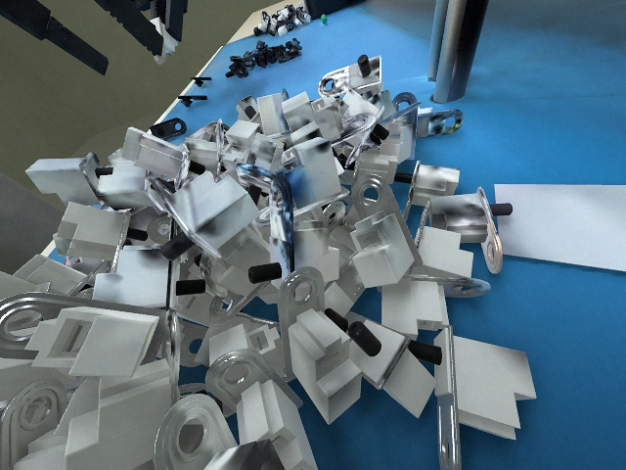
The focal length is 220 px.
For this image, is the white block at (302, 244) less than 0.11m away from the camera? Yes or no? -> Yes.
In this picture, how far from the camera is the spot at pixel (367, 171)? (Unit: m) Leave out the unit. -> 0.114
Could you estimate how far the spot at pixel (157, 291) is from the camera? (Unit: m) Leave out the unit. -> 0.078
